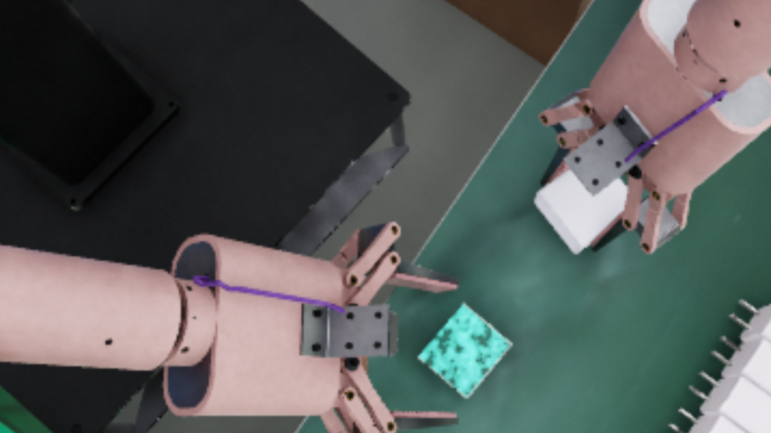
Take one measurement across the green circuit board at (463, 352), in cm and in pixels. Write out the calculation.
Actual size ≈ 4.8 cm
Endpoints: (441, 379), (488, 323)
Size in pixels = sqrt((488 - 441)^2 + (379 - 323)^2) = 73 px
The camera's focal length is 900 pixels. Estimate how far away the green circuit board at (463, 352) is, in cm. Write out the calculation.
Distance = focal length * actual size / size in pixels = 900 * 4.8 / 73 = 59.2 cm
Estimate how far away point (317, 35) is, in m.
1.123
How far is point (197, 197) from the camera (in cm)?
107.4
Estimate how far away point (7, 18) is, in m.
0.765
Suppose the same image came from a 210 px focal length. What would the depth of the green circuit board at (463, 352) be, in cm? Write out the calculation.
Distance = focal length * actual size / size in pixels = 210 * 4.8 / 73 = 13.8 cm
